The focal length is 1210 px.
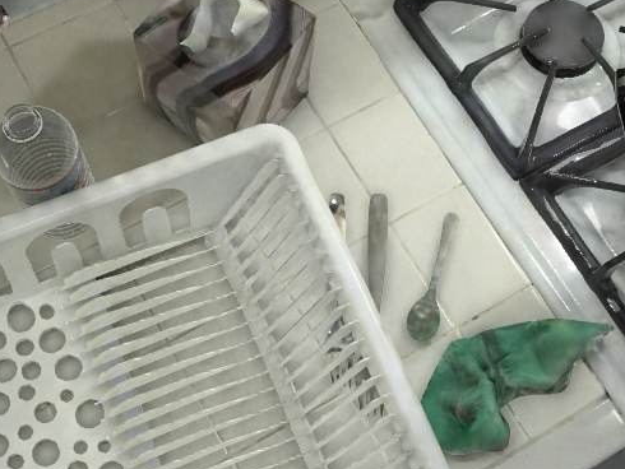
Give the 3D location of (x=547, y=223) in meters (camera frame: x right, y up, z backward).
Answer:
(0.214, 0.010, -1.101)

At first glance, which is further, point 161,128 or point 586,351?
point 161,128

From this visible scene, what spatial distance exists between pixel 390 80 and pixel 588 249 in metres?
0.241

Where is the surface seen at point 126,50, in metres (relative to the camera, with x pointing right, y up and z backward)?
(-0.177, 0.176, -1.143)

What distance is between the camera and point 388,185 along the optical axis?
1.101 m

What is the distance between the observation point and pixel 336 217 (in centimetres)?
108.4

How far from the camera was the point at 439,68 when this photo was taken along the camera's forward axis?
45.61 inches

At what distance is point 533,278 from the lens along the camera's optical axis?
42.45 inches

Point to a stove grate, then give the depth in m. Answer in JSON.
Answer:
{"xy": [580, 165], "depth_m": 1.119}

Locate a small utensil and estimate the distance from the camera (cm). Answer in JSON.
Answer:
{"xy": [416, 321], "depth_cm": 104.9}

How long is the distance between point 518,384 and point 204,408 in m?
0.262

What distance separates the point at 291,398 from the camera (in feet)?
3.282

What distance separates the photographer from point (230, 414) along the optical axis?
1020 millimetres

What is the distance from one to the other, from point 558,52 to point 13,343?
0.577 meters

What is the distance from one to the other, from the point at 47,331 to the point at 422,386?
0.322 meters

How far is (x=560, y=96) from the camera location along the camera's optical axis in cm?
117.9

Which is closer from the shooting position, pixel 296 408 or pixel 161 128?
pixel 296 408

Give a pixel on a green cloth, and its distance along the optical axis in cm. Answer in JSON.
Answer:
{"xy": [518, 349], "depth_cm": 101.0}

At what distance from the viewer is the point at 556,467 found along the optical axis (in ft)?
3.318
